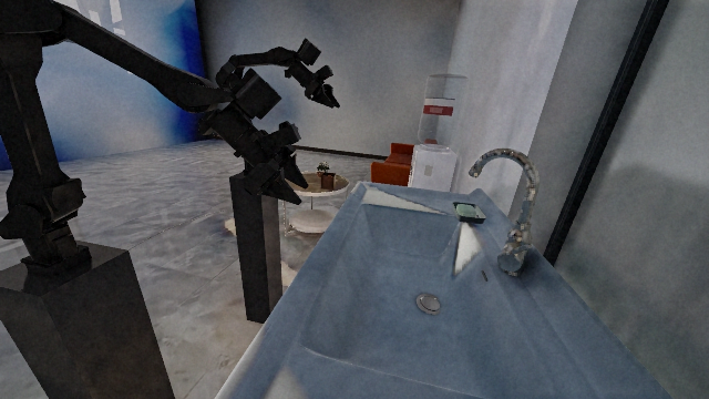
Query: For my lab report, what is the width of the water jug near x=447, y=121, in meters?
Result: 0.249 m
